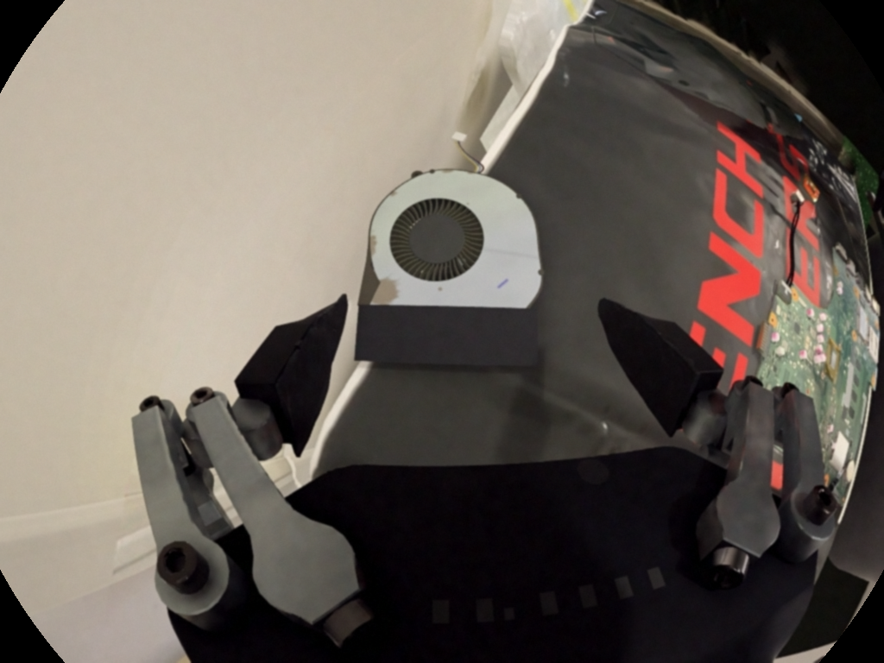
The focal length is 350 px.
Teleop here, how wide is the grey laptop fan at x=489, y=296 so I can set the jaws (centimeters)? Close to 8.2 cm.
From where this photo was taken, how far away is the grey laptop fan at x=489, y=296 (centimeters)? Somewhere near 15.3 cm.
